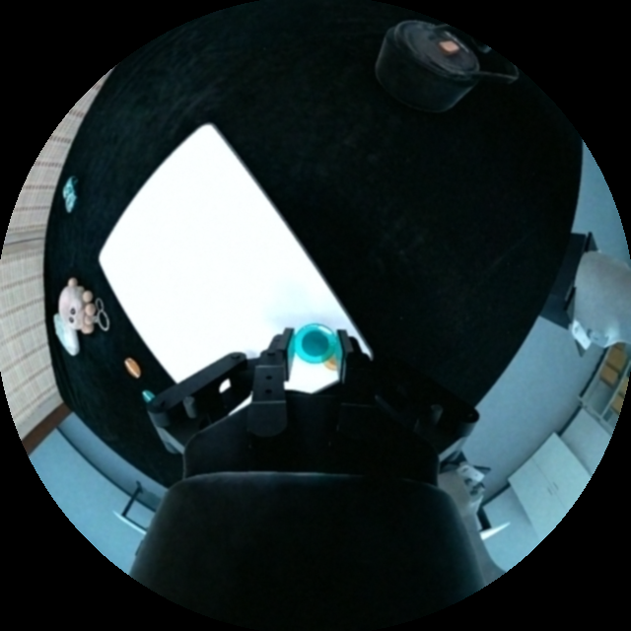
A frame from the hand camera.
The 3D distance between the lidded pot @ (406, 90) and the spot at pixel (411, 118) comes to 0.034 m.
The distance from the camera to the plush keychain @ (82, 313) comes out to 0.195 m.
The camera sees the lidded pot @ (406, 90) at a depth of 0.110 m.
